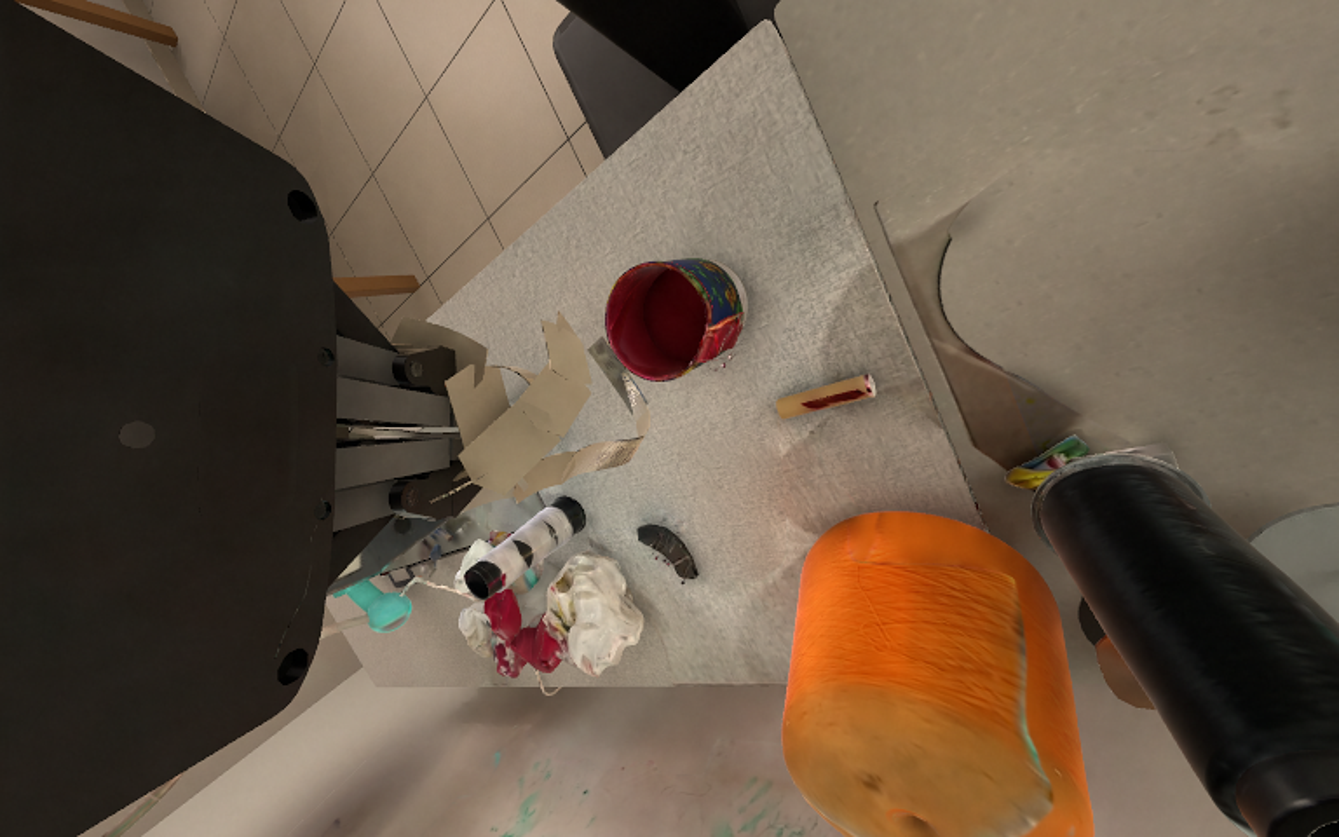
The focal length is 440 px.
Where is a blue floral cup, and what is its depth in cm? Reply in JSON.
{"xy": [668, 328], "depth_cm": 35.1}
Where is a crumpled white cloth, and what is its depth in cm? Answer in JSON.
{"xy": [588, 597], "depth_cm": 47.0}
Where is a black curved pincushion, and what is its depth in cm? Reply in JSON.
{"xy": [680, 562], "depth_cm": 46.0}
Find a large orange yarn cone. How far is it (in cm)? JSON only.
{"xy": [919, 705], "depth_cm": 20.5}
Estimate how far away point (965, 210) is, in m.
0.29
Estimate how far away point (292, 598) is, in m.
0.07
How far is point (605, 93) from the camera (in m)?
0.90
